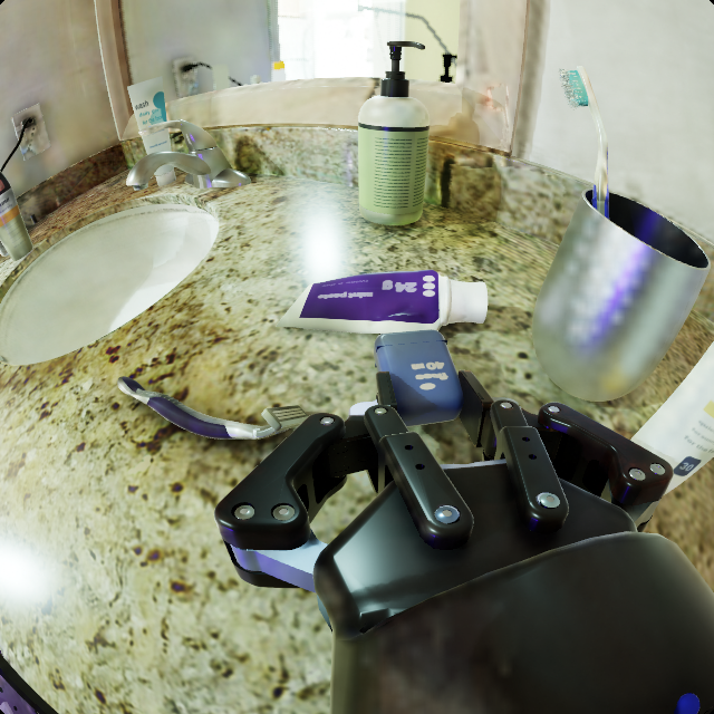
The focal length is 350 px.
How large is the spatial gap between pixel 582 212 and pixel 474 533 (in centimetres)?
14.8

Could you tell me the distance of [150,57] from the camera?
0.400 m

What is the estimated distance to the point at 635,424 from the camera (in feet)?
0.554

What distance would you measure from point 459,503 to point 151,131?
50.8 cm

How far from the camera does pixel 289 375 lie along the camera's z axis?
0.661ft

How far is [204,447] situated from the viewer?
6.61 inches

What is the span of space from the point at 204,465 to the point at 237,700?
4.60 inches

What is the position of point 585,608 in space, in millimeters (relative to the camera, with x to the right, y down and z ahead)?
(26, 29, 26)

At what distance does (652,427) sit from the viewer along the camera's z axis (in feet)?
0.376

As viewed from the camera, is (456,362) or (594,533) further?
(456,362)

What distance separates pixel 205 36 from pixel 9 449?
59.7 centimetres

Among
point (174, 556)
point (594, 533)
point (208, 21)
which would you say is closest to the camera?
point (594, 533)

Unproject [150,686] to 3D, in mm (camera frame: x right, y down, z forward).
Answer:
(-91, 144, 81)

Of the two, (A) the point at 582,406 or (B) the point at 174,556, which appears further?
(A) the point at 582,406

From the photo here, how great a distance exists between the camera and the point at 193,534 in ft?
0.445

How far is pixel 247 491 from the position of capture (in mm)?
82

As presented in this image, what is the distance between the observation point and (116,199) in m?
0.480
